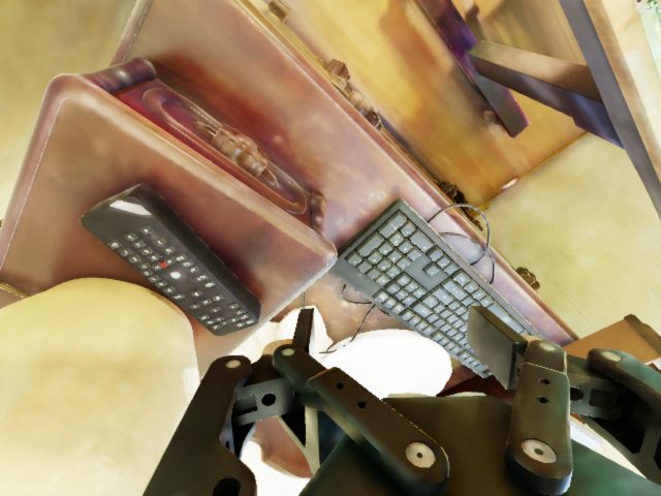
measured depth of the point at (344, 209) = 39.0 cm.
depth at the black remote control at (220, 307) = 28.1 cm.
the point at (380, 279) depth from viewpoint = 43.0 cm.
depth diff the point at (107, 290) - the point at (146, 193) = 4.7 cm.
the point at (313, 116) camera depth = 31.9 cm.
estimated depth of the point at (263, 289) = 30.5 cm.
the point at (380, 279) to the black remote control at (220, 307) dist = 22.8 cm.
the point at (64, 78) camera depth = 19.0 cm.
